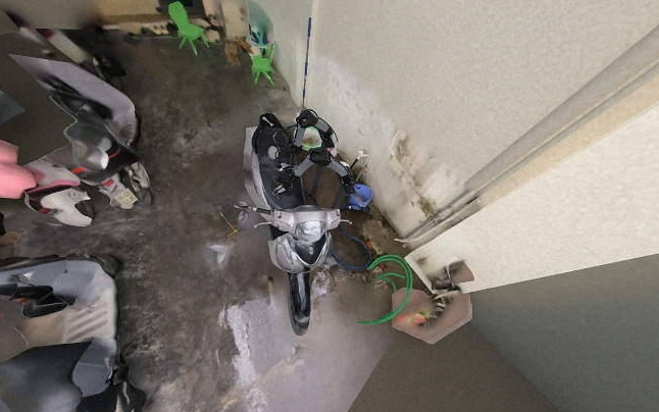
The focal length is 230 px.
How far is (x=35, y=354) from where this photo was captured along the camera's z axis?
3.939 feet

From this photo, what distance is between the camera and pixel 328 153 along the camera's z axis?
4.668 ft

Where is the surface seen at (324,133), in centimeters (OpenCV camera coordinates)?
(-4.7, -59.1, 184.9)

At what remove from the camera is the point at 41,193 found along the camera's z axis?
5.679 ft

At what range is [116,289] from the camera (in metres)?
1.727

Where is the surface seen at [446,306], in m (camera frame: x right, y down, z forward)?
(1.003, 0.871, 2.036)

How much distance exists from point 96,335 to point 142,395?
1.767ft

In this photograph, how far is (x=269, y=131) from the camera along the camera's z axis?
81.34 inches

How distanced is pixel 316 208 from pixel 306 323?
2.912 feet

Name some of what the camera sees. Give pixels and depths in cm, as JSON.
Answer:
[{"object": "silver scooter", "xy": [302, 234], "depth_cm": 143.5}, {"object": "hexagonal container", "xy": [423, 320], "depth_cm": 193.0}, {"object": "parked scooter", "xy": [94, 143], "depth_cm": 179.5}]

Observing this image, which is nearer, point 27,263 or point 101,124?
point 27,263

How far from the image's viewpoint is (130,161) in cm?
202.2

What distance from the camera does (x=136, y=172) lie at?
2.246 metres

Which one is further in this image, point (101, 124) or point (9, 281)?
point (101, 124)

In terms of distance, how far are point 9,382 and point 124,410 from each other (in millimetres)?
595

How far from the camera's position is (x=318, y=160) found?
138.6 centimetres

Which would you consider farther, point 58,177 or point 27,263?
point 58,177

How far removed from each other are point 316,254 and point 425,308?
1131mm
